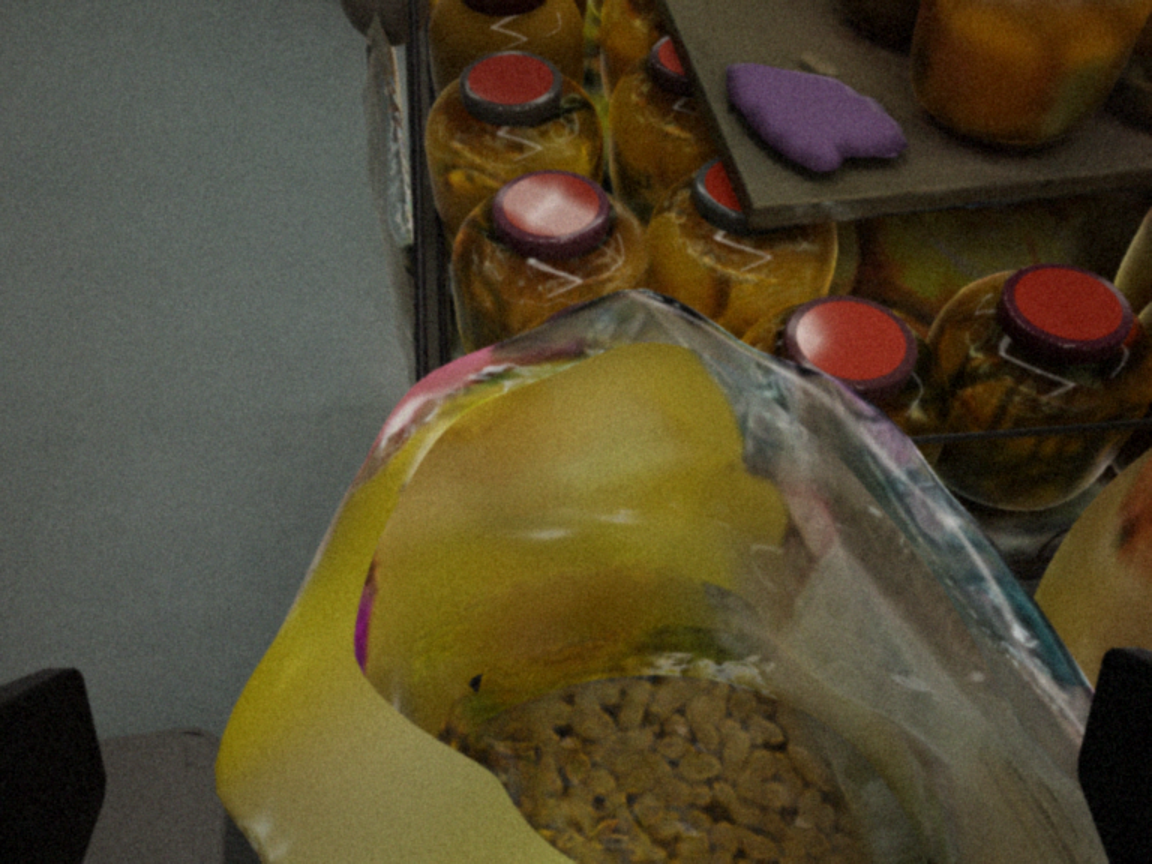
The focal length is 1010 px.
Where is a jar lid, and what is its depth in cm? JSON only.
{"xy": [482, 81], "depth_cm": 71.0}
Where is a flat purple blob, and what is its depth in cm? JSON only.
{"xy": [765, 96], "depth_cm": 64.2}
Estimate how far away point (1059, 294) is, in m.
0.578
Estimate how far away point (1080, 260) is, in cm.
79.3
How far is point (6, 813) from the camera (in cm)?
7.8
